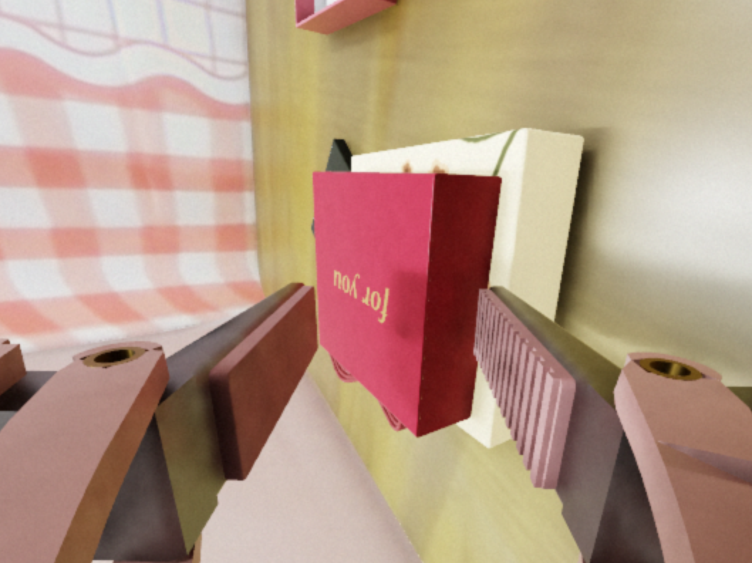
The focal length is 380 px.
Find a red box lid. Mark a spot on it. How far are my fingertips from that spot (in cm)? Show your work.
Where the fingertips would meet: pixel (396, 317), depth ≈ 11.1 cm
Red box lid: pixel (381, 286), depth ≈ 12.8 cm
Ahead = object depth - fingertip depth = 12.8 - 11.1 = 1.7 cm
Right of the fingertips ≈ -0.5 cm
Down from the fingertips ≈ -1.1 cm
Distance = √(ahead² + right² + down²) = √(1.7² + (-0.5)² + (-1.1)²) = 2.1 cm
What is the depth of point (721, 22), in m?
0.09
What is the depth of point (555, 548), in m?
0.16
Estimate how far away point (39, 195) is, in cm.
36.8
